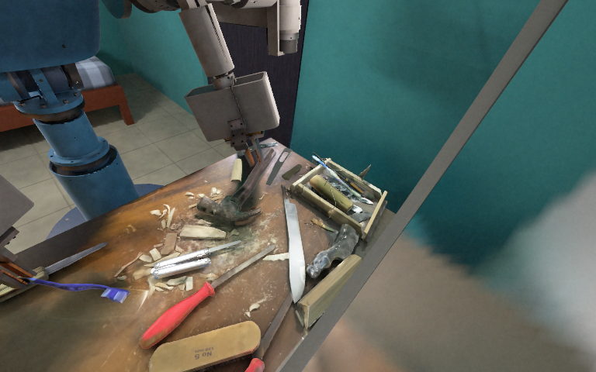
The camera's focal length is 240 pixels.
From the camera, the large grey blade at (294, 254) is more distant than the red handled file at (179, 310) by 11.5 cm.
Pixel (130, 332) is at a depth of 36.6 cm.
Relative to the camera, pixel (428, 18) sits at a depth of 75.8 cm.
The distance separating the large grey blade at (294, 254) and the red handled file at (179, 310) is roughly 21.6 cm.
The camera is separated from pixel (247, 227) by 52.8 cm.
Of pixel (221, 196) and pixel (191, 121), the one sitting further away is pixel (191, 121).
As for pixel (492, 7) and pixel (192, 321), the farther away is pixel (492, 7).
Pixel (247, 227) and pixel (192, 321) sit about 19.7 cm from each other.
